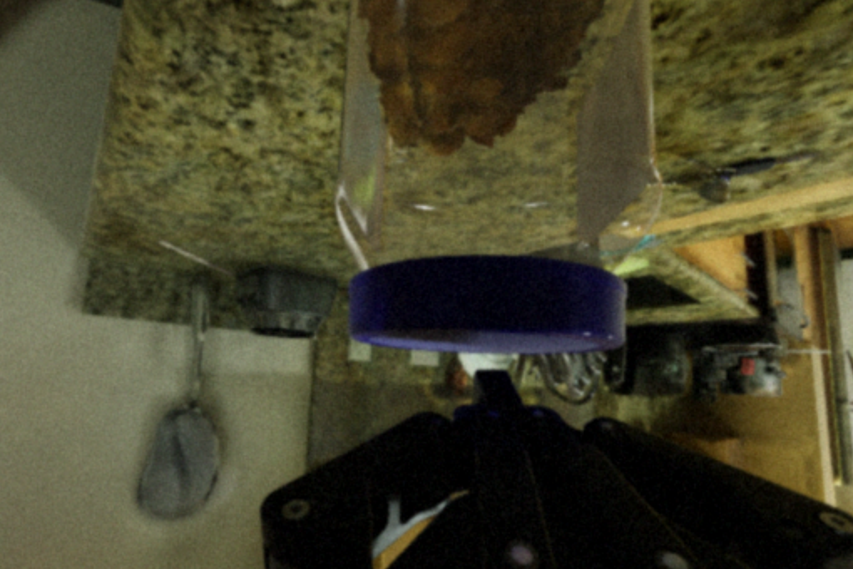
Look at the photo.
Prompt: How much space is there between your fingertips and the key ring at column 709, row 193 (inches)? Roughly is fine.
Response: 14 in

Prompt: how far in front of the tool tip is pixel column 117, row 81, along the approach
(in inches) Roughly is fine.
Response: 6 in

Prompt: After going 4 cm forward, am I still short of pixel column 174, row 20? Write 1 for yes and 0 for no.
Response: 1

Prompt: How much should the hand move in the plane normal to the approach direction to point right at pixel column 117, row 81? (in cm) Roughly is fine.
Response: 24 cm to the left, 16 cm up

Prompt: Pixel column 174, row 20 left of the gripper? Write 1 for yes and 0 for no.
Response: 1

